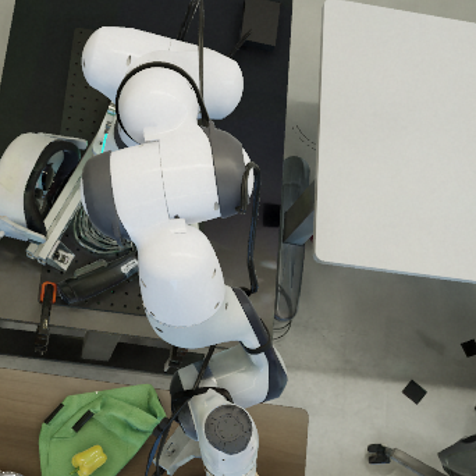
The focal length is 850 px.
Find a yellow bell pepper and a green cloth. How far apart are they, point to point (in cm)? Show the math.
Yellow bell pepper: at (96, 459), depth ≈ 158.2 cm
Green cloth: at (59, 440), depth ≈ 161.8 cm
Difference across the image ≈ 8.0 cm
Depth difference = 161.8 - 158.2 = 3.6 cm
Total distance = sqrt(difference across the image^2 + depth difference^2) = sqrt(8.0^2 + 3.6^2) = 8.8 cm
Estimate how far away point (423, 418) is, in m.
2.49
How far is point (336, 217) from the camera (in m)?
1.84
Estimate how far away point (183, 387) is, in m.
1.29
